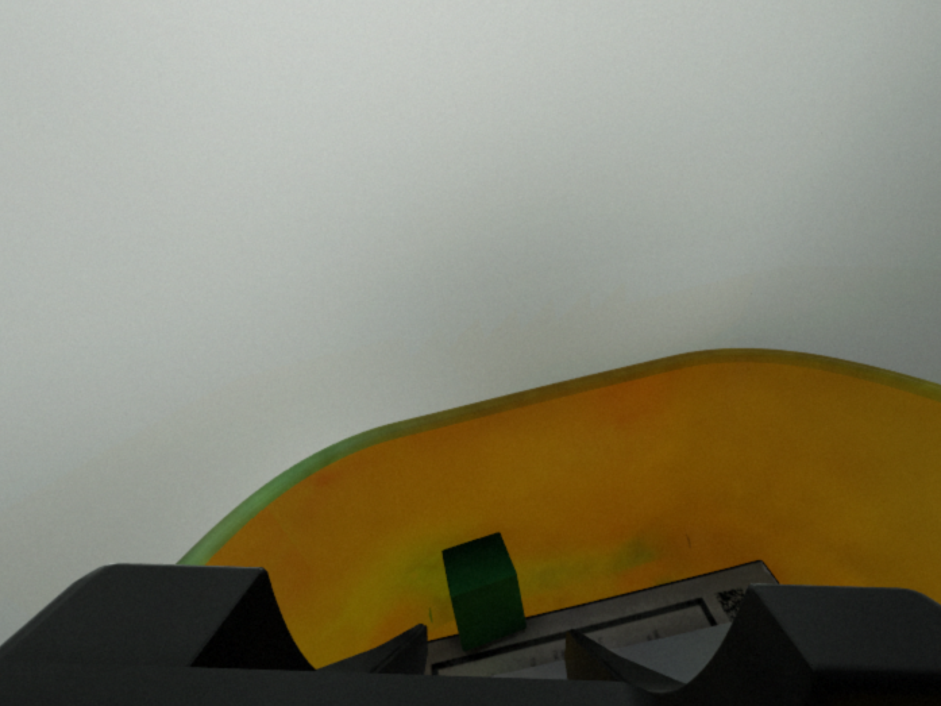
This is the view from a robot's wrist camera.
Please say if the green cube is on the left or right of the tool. Left.
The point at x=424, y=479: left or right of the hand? Left.
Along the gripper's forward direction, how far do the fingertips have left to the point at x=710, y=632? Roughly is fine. 1 inch.
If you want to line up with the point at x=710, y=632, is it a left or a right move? Right.
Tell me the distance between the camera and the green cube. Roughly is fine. 7 inches.
